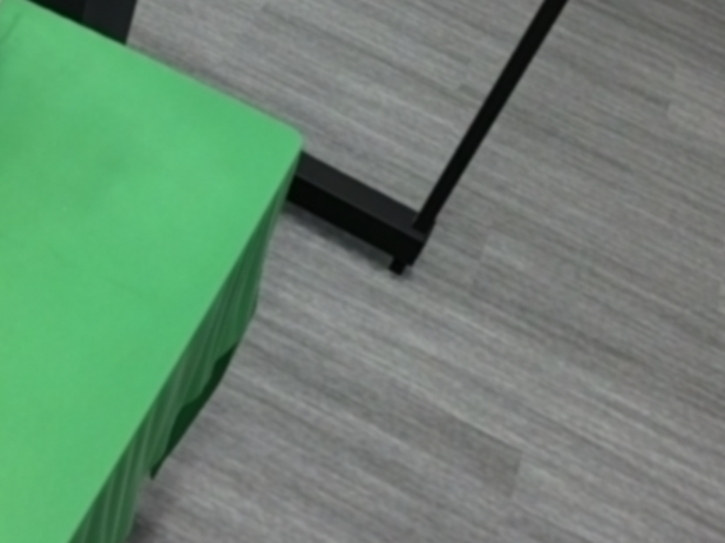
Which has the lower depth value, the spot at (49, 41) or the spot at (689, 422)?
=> The spot at (49, 41)
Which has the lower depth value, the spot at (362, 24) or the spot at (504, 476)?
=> The spot at (504, 476)
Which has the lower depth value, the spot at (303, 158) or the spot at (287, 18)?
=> The spot at (303, 158)
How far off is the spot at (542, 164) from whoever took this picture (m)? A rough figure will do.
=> About 2.2 m
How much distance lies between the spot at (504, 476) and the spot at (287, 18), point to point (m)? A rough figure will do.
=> About 1.0 m
